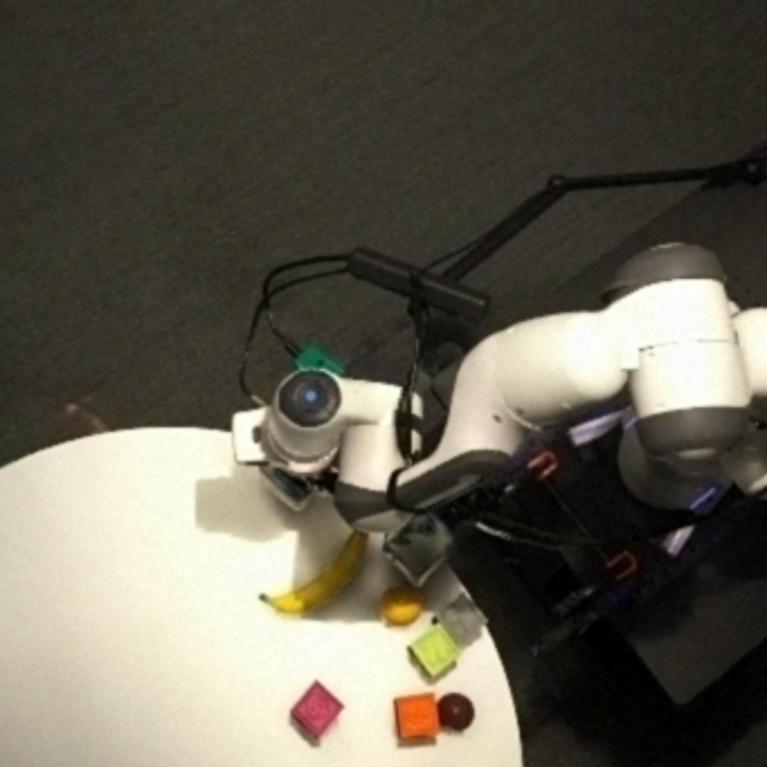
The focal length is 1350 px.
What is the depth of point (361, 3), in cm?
305.5
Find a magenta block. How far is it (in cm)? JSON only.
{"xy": [318, 711], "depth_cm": 183.4}
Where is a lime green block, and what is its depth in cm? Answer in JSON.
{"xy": [432, 648], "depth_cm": 186.8}
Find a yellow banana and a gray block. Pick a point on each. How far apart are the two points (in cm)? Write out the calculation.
Yellow banana: pixel (354, 547), depth ≈ 191.7 cm
Gray block: pixel (464, 624), depth ≈ 187.9 cm
Offset across the image ≈ 18.6 cm
Depth offset = 191.7 - 187.9 = 3.8 cm
Distance = √(offset across the image² + depth offset²) = √(18.6² + 3.8²) = 19.0 cm
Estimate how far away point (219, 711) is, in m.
1.872
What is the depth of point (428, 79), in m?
3.014
